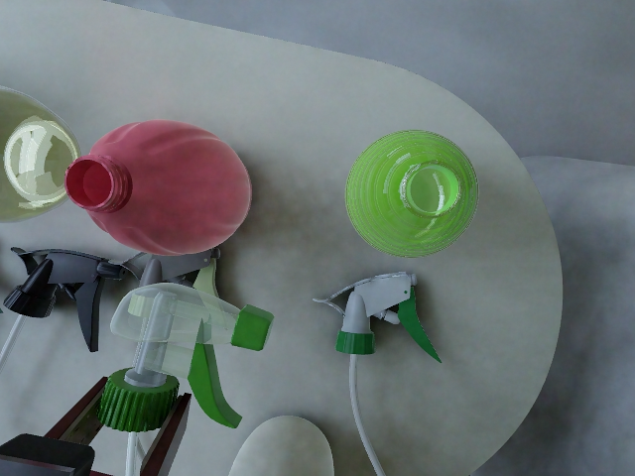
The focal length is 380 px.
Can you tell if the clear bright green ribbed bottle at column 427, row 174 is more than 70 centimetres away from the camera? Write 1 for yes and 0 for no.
0
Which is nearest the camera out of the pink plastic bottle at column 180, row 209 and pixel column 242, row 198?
The pink plastic bottle at column 180, row 209
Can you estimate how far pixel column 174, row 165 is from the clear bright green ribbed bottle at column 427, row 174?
18.6 centimetres
